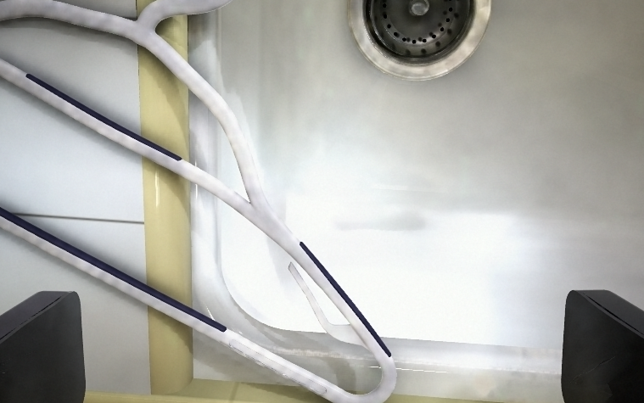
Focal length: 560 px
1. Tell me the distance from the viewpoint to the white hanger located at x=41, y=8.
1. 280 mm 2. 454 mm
1. 280 mm
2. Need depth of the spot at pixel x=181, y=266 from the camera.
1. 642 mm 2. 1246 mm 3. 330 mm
3. 330 mm
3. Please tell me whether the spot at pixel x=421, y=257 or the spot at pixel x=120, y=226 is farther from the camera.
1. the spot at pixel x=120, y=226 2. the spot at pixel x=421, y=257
2. the spot at pixel x=421, y=257
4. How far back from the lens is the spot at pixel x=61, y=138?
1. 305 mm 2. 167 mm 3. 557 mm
1. 305 mm
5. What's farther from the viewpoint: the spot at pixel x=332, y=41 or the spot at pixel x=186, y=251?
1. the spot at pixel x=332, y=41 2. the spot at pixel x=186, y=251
1. the spot at pixel x=332, y=41
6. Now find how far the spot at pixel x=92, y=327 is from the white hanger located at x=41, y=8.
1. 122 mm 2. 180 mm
2. 180 mm
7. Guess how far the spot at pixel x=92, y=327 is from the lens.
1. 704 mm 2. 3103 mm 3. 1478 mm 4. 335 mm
4. 335 mm
